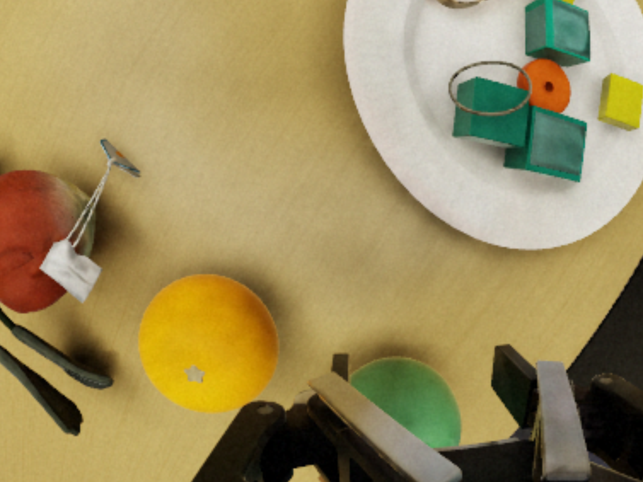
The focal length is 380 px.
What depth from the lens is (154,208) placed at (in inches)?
8.16

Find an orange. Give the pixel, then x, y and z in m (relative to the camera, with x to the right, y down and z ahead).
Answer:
[196,344], at (-0.058, 0.047, 0.164)

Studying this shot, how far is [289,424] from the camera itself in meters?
0.10

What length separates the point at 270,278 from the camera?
219 millimetres

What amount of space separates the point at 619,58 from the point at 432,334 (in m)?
0.23

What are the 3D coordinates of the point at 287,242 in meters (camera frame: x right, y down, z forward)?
(-0.019, 0.001, 0.214)

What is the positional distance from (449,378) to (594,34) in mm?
265

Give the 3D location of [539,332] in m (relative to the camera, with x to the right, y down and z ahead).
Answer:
(0.156, 0.064, 0.234)

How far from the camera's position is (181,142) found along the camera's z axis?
20.0cm

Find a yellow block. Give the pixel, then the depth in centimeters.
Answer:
[623,94], 17.4 centimeters

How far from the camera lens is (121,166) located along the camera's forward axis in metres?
0.19

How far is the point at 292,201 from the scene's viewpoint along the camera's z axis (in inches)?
8.24

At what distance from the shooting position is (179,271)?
0.22 m

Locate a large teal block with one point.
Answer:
[567, 145]

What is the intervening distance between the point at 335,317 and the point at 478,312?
0.09 m

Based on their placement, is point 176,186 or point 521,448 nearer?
point 521,448

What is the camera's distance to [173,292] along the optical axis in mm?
177

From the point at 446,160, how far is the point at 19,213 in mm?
220

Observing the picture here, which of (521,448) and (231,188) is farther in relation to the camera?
(231,188)
